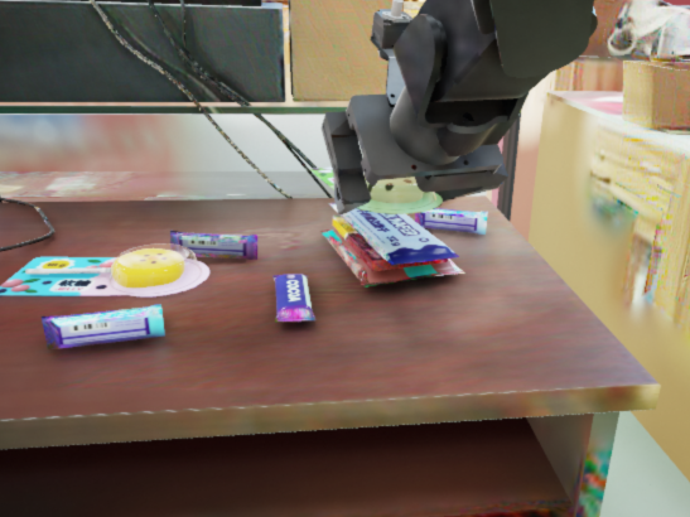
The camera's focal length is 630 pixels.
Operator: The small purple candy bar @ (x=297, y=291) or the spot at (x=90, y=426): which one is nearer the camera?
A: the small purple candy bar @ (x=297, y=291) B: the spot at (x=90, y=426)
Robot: B: the spot at (x=90, y=426)
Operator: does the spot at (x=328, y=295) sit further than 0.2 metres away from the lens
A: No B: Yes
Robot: B: Yes
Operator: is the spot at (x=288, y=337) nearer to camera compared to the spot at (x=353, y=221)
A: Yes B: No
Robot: A: Yes
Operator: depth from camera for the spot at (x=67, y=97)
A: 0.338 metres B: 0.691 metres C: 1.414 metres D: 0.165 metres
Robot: B: 0.691 metres
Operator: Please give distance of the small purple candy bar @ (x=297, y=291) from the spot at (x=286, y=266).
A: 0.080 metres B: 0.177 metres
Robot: A: 0.080 metres
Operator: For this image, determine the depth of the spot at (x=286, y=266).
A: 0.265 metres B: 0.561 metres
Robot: B: 0.561 metres
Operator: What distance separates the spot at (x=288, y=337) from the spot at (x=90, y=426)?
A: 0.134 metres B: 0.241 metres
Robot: A: 0.134 metres
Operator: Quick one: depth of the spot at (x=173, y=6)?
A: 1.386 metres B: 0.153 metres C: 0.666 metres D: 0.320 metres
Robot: C: 0.666 metres
